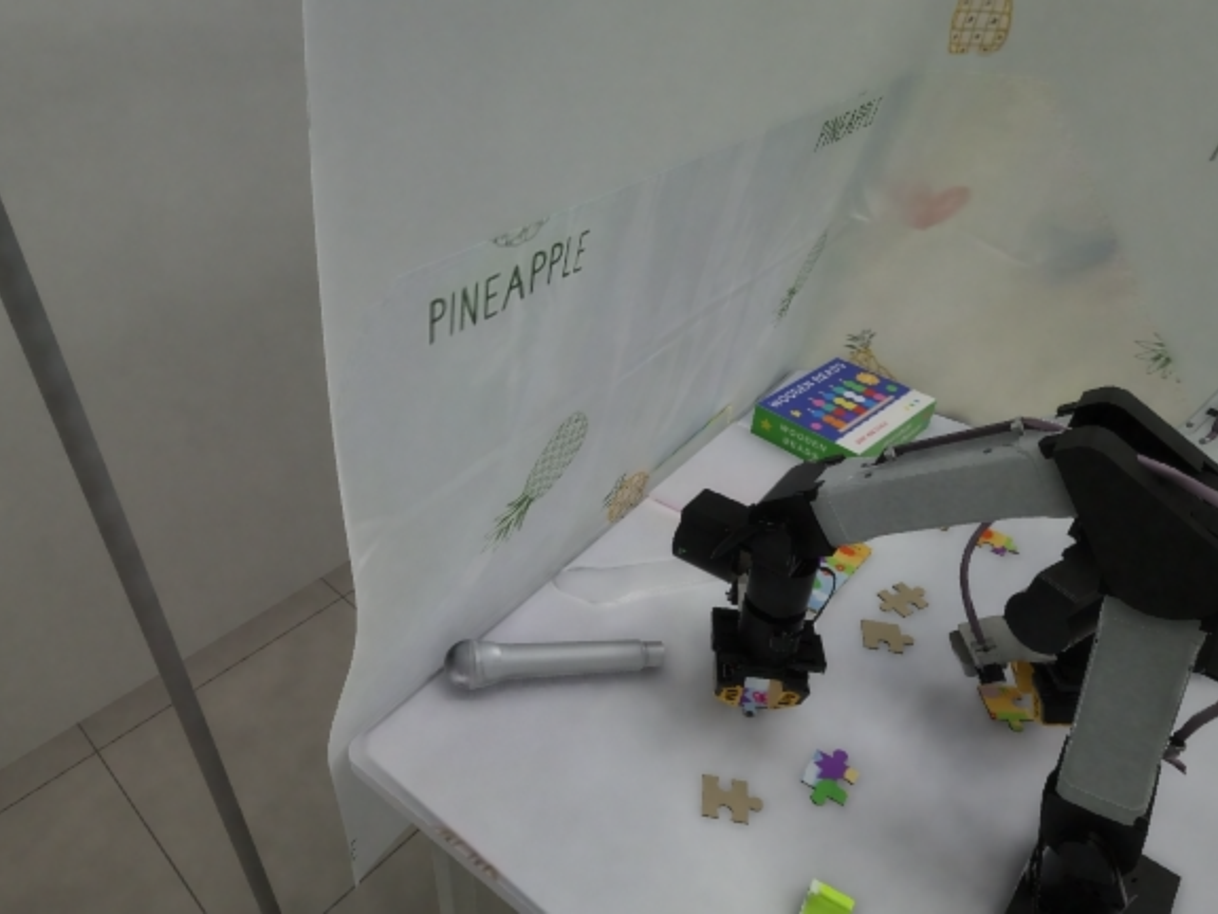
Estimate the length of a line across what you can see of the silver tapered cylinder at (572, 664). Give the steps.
Real span ~ 23.6 cm
Endpoints: (444, 664), (661, 664)
Span in pixels = 661 - 444 = 217 px
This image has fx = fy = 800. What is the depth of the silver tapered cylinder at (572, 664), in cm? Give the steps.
Depth = focal length * real span / span in pixels = 800 * 23.6 / 217 = 87.0 cm
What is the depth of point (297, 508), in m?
1.88
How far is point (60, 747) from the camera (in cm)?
163.8
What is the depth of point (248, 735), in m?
1.66
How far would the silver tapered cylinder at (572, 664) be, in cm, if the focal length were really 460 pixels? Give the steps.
Depth = focal length * real span / span in pixels = 460 * 23.6 / 217 = 50.0 cm
